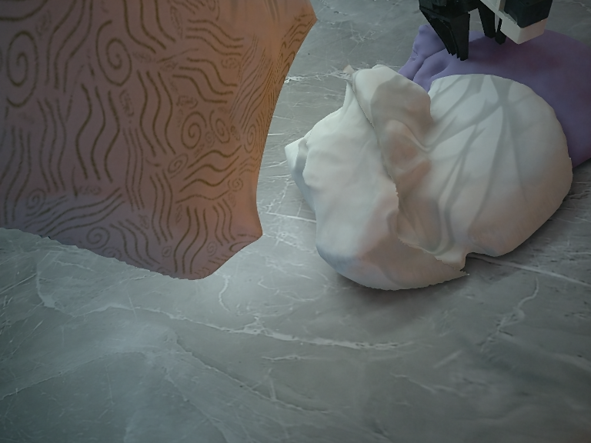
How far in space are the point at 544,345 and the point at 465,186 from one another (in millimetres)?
146

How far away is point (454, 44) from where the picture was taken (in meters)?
0.746

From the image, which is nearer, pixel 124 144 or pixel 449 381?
pixel 124 144

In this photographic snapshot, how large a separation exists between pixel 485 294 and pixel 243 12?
14.16 inches

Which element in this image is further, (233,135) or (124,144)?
(233,135)

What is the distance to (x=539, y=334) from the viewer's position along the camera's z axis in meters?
0.560

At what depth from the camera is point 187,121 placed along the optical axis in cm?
31.7

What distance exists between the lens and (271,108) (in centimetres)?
39.4

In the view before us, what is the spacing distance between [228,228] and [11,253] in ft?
1.471

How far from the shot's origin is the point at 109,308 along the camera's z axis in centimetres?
65.7

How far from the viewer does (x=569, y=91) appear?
0.683 m

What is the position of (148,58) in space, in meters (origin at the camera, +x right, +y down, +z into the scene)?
(-0.060, -0.067, 0.287)

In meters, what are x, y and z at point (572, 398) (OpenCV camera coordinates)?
(0.209, 0.133, 0.525)

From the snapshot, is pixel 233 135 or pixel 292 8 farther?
pixel 292 8

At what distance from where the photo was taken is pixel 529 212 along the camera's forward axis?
606mm

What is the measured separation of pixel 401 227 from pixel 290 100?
0.858 feet

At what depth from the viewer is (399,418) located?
538 millimetres
